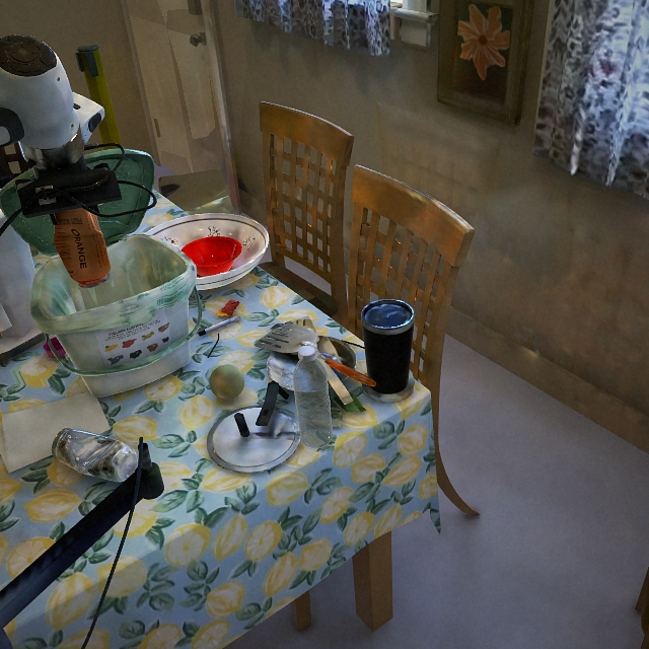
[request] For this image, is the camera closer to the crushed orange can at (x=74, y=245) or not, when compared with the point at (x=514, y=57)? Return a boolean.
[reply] true
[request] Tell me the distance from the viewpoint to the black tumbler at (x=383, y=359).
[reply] about 4.0 feet
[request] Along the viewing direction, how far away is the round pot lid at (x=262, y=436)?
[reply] about 4.0 feet
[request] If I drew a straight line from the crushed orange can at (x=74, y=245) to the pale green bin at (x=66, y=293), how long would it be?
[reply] about 0.6 feet
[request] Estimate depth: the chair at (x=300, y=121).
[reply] about 6.7 feet
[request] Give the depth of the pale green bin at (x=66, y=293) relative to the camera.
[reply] about 4.4 feet
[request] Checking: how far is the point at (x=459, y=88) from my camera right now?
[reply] about 7.1 feet
